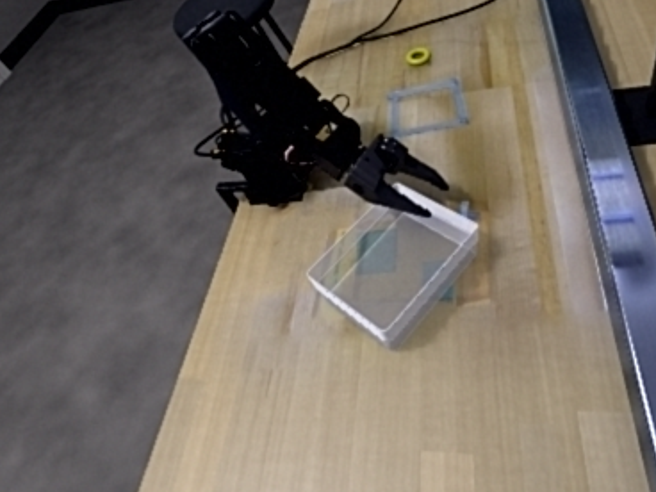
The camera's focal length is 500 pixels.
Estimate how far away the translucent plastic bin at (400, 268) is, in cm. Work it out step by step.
True size ~ 15.9 cm
Edges: (347, 317), (440, 205)
Apparent size = sqrt((440 - 347)**2 + (317 - 205)**2) = 146 px
Distance from the camera = focal length * true size / apparent size = 500 * 15.9 / 146 = 54.5 cm
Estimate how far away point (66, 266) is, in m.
1.920
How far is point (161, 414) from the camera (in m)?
1.436
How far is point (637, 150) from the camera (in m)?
0.593
